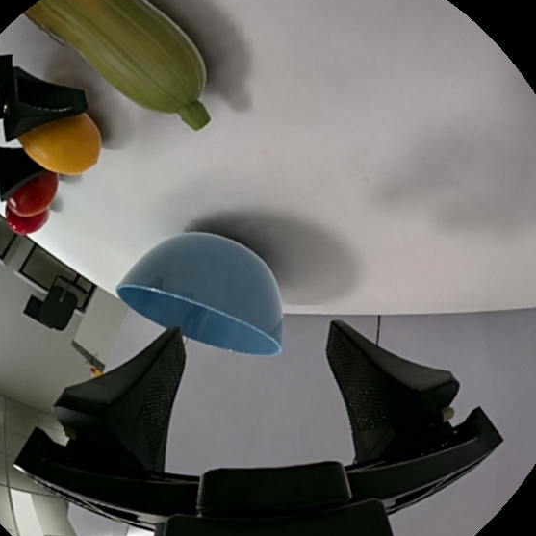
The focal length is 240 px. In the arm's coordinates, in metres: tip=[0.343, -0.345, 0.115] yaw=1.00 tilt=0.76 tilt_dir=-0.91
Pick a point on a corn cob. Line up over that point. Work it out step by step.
Corn cob: pixel (139, 63)
Going straight down, the gripper lands at: (295, 182)
Gap right in the image ~ -0.076 m
Gap up in the image ~ 0.106 m
Image right, in the arm's axes = (cos(yaw), sin(yaw)) = (cos(1.00), sin(1.00)) = (0.540, 0.841)
Image up, in the arm's axes = (-sin(yaw), cos(yaw)) = (-0.841, 0.540)
Move = gap right * image right + gap up * image up = -0.076 * (0.540, 0.841) + 0.106 * (-0.841, 0.540) = (-0.130, -0.007) m
Goal = tip + move = (0.343, -0.345) + (-0.130, -0.007) = (0.213, -0.352) m
Length of the move = sqrt((-0.130)**2 + (-0.007)**2) = 0.130 m
Already lined up (within 0.02 m)? 0.130 >= 0.02, so no
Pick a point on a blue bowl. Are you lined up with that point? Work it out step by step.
Blue bowl: pixel (228, 283)
Going straight down, the gripper lands at: (295, 182)
Gap right in the image ~ -0.035 m
Gap up in the image ~ -0.050 m
Image right, in the arm's axes = (cos(yaw), sin(yaw)) = (cos(1.00), sin(1.00)) = (0.540, 0.841)
Image up, in the arm's axes = (-sin(yaw), cos(yaw)) = (-0.841, 0.540)
Move = gap right * image right + gap up * image up = -0.035 * (0.540, 0.841) + (-0.050) * (-0.841, 0.540) = (0.023, -0.056) m
Goal = tip + move = (0.343, -0.345) + (0.023, -0.056) = (0.366, -0.401) m
Length of the move = sqrt(0.023**2 + (-0.056)**2) = 0.061 m
Lined up (within 0.02 m)? 0.061 >= 0.02, so no
